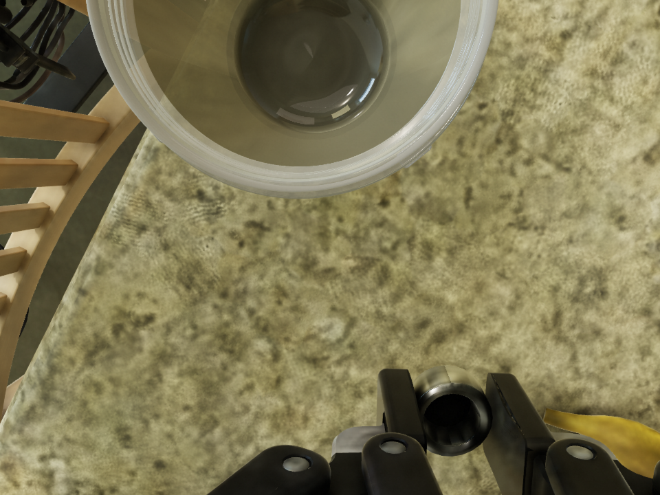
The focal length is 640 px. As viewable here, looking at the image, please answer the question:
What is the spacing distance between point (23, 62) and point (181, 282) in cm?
39.0

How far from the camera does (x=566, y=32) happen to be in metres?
0.300

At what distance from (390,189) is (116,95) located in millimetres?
323

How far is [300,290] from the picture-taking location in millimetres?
323

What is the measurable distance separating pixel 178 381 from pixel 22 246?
1.009ft

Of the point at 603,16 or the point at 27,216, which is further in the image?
the point at 27,216

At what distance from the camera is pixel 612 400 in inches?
13.11

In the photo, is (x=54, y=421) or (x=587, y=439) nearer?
(x=587, y=439)

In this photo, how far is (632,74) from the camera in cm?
30.4

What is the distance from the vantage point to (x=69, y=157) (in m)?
0.548

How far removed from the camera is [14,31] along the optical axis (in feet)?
4.007

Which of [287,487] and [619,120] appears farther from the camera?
[619,120]

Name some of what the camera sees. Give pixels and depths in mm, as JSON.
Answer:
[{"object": "wooden chair", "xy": [26, 244], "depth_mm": 562}]

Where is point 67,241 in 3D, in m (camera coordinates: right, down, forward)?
(-0.530, -0.012, 1.293)

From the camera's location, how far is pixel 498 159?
31.1 centimetres

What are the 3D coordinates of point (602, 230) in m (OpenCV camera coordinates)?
(0.136, -0.008, 0.317)

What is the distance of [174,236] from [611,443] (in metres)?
0.241

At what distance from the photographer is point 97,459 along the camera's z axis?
0.341 metres
